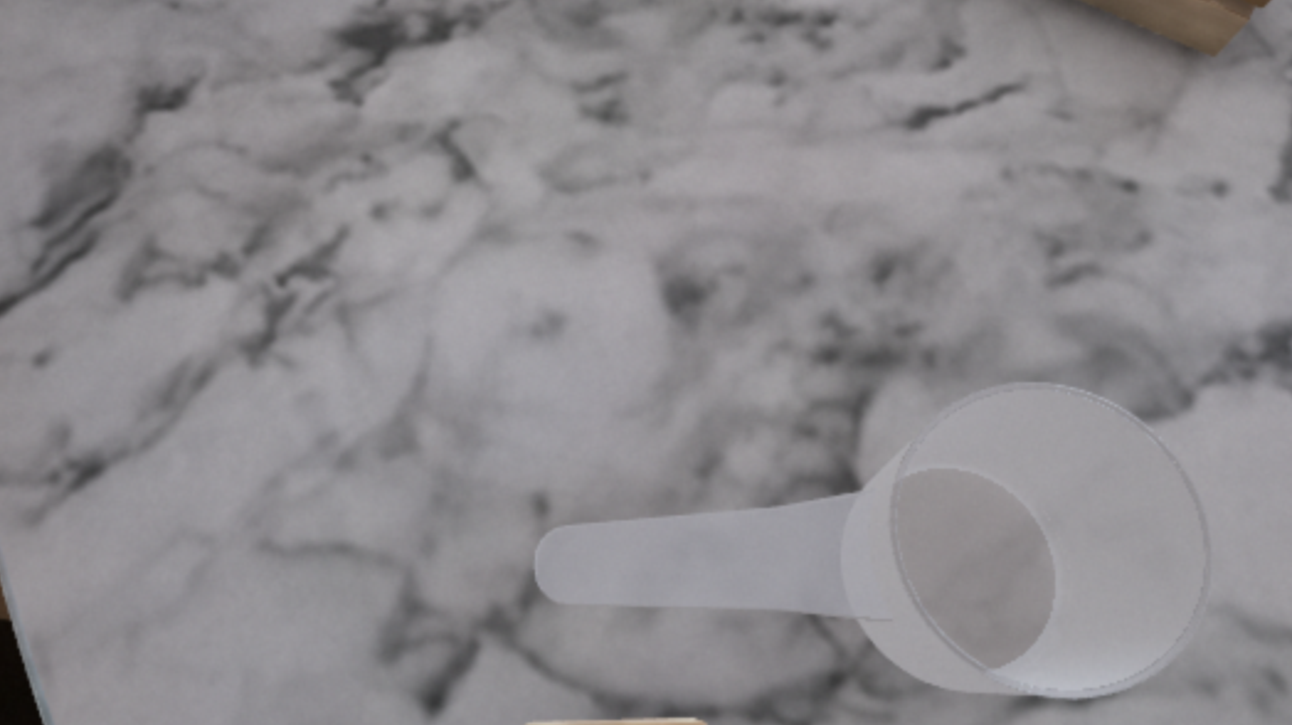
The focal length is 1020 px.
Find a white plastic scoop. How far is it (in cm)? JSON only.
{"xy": [1135, 563], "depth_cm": 17.3}
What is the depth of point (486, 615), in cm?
19.6
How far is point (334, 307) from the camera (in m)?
0.22
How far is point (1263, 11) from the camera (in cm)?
24.6
